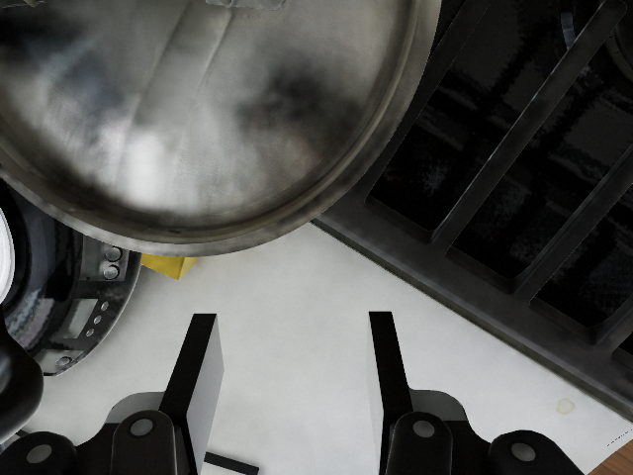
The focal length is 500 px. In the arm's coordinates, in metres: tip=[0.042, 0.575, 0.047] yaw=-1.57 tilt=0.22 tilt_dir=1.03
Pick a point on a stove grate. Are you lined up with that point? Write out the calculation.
Stove grate: pixel (601, 353)
Where the gripper would land: (347, 217)
Offset right in the image ~ 0.135 m
Offset up in the image ~ -0.066 m
Image right, in the arm's axes = (cos(yaw), sin(yaw)) = (cos(-1.57), sin(-1.57)) = (0.001, -1.000)
Image up, in the arm's axes = (-sin(yaw), cos(yaw)) = (1.000, 0.001)
Move = offset right * image right + offset up * image up = 0.135 * (0.001, -1.000) + (-0.066) * (1.000, 0.001) = (-0.066, -0.135) m
Target = tip + move = (0.042, 0.575) + (-0.066, -0.135) = (-0.024, 0.440) m
Length of the move = sqrt((-0.066)**2 + (-0.135)**2) = 0.150 m
Lined up (within 0.02 m)? 0.150 >= 0.02, so no
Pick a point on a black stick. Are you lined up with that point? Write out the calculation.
Black stick: pixel (211, 456)
Where the gripper would land: (347, 217)
Offset right in the image ~ -0.105 m
Offset up in the image ~ -0.210 m
Image right, in the arm's axes = (cos(yaw), sin(yaw)) = (cos(-1.57), sin(-1.57)) = (0.001, -1.000)
Image up, in the arm's axes = (-sin(yaw), cos(yaw)) = (1.000, 0.001)
Move = offset right * image right + offset up * image up = -0.105 * (0.001, -1.000) + (-0.210) * (1.000, 0.001) = (-0.210, 0.105) m
Target = tip + move = (0.042, 0.575) + (-0.210, 0.105) = (-0.168, 0.680) m
Length of the move = sqrt((-0.210)**2 + 0.105**2) = 0.235 m
Lined up (within 0.02 m)? 0.235 >= 0.02, so no
